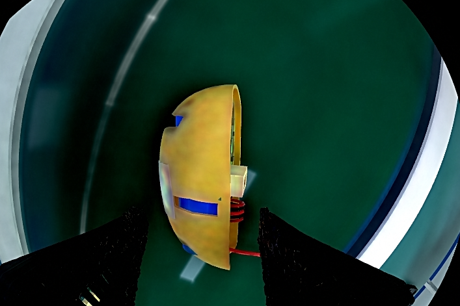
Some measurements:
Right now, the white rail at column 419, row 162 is 17 centimetres from the gripper tips.
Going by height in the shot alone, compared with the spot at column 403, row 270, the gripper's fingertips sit higher.
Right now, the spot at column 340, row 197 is 9 centimetres from the gripper tips.
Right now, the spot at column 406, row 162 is 16 centimetres from the gripper tips.
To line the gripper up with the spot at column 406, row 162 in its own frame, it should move 16 centimetres right and 3 centimetres up.
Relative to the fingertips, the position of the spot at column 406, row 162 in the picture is higher.
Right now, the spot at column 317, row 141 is 8 centimetres from the gripper tips.
